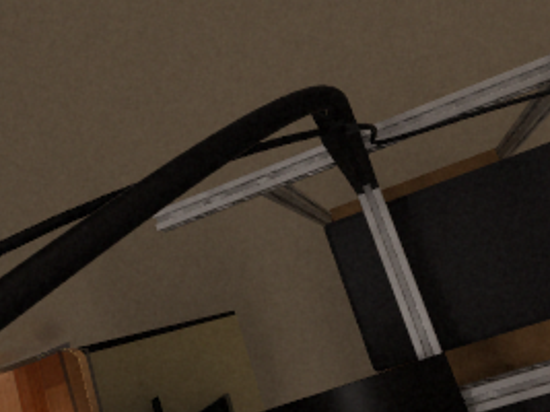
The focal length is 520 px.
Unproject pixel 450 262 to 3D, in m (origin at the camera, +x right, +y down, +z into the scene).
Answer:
(0.175, 0.056, 0.511)

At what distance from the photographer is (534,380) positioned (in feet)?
1.37

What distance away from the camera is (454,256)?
51.1 centimetres

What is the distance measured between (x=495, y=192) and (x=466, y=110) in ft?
0.34

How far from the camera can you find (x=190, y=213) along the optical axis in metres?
0.50

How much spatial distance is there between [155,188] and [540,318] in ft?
1.46

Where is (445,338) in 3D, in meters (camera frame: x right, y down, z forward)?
(0.169, 0.130, 0.504)

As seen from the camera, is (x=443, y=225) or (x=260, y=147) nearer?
(x=260, y=147)

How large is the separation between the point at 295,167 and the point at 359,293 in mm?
149

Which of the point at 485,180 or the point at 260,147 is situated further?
the point at 485,180

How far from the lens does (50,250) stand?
0.494ft

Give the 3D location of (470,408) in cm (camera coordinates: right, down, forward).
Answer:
(16.1, 16.6, 42.1)

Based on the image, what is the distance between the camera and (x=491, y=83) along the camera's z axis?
44.6cm

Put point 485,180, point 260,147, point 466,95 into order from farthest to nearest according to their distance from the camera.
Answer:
1. point 485,180
2. point 466,95
3. point 260,147

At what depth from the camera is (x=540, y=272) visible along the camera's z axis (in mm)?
489

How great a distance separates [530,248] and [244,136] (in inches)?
15.86

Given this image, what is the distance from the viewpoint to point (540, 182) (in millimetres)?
499

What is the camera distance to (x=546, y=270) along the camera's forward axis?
1.601ft

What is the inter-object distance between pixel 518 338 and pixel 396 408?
443 millimetres

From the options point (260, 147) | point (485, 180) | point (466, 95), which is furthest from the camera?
point (485, 180)

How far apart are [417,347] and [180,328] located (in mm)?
464

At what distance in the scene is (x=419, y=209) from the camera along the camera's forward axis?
0.53 metres
